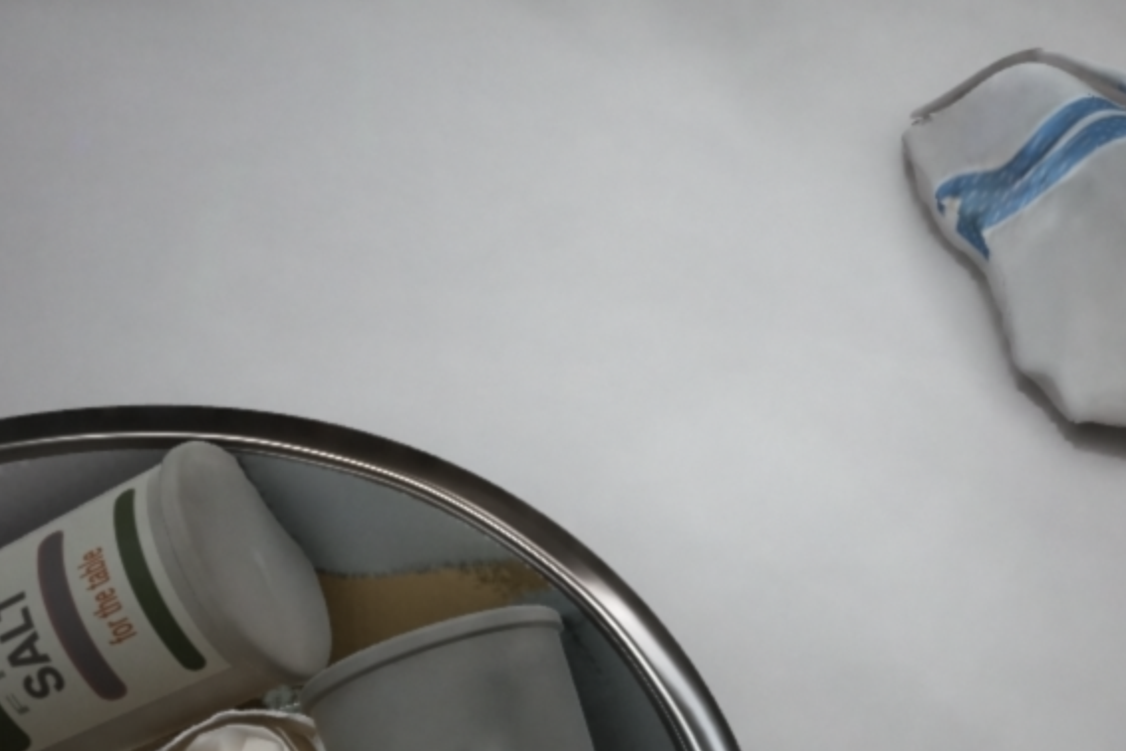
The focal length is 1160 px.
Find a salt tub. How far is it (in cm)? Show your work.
Pixel: (70, 640)
Opposite edges: (66, 514), (157, 738)
Size in pixels = √((157 - 66)² + (738 - 514)²) = 242 px
Actual size ≈ 3.9 cm
Depth = focal length · actual size / size in pixels = 1160 · 3.9 / 242 = 18.7 cm
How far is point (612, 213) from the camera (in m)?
0.378
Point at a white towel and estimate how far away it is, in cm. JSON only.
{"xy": [1097, 283], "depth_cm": 34.0}
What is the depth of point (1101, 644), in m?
0.305
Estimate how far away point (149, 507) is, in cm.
17.9
